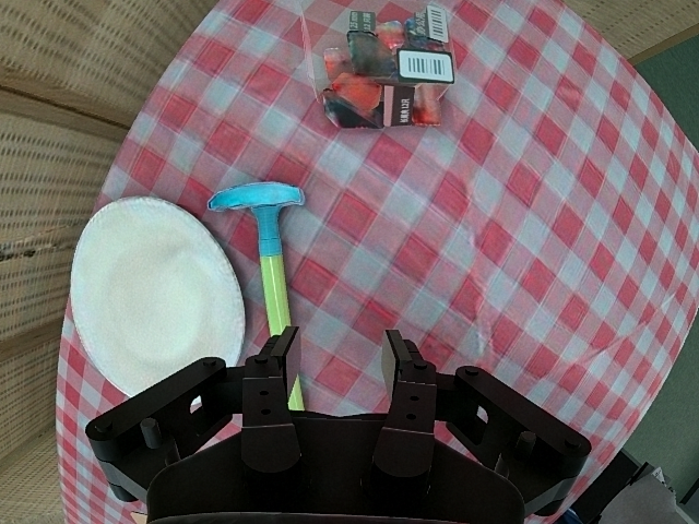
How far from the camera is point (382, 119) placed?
24.1 centimetres

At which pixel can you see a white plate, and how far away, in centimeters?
(127, 301), 26.3 centimeters

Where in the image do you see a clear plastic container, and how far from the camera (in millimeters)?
[389,104], 221 millimeters

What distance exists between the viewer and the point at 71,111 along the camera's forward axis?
0.362m

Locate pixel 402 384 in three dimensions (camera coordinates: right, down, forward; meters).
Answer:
(0.016, 0.036, 0.089)

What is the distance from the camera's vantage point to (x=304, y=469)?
0.195ft

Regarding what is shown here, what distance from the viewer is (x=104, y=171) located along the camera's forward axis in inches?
20.88

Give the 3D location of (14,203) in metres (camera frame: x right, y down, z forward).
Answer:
(-0.565, -0.099, 0.325)

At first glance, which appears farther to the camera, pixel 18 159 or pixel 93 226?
pixel 18 159

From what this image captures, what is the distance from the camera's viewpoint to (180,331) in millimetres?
266

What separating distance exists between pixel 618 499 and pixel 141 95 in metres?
1.195

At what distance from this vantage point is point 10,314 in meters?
0.381

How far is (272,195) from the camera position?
238 mm

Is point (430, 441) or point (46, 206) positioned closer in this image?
point (430, 441)

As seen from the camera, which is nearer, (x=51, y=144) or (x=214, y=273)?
(x=214, y=273)

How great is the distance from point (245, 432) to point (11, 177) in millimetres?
597

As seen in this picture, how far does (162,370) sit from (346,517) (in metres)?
0.315

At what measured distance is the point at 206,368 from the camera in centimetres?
10.0

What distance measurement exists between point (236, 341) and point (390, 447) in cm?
21.9
